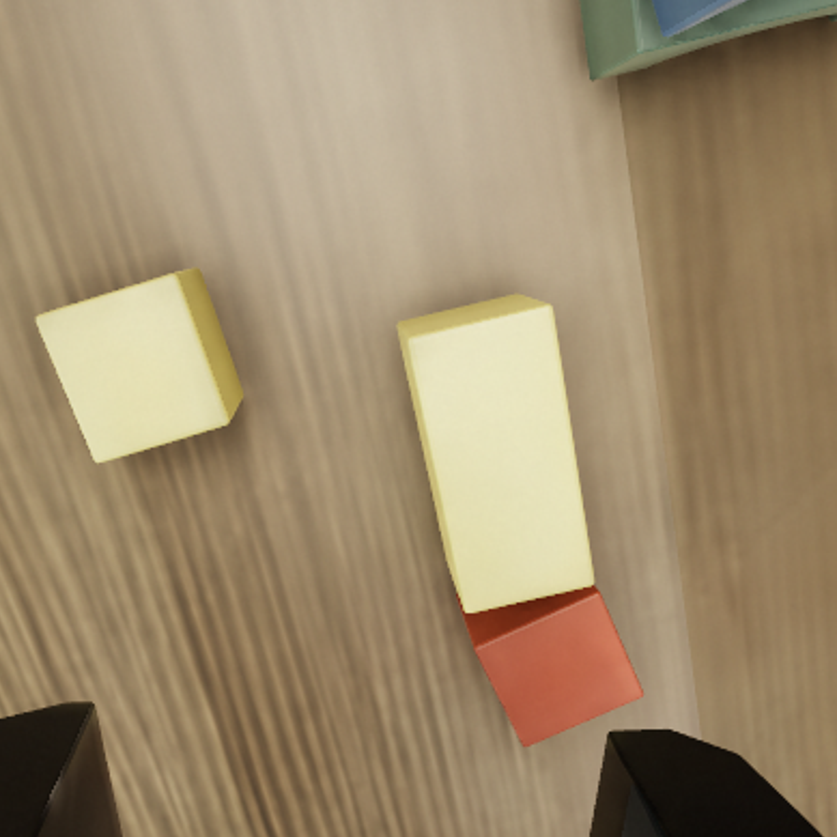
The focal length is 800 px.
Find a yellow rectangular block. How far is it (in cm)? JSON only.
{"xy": [485, 375], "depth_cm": 15.3}
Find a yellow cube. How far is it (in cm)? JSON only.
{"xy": [136, 336], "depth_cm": 14.8}
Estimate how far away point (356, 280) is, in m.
0.17
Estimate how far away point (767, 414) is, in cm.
18.7
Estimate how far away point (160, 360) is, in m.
0.15
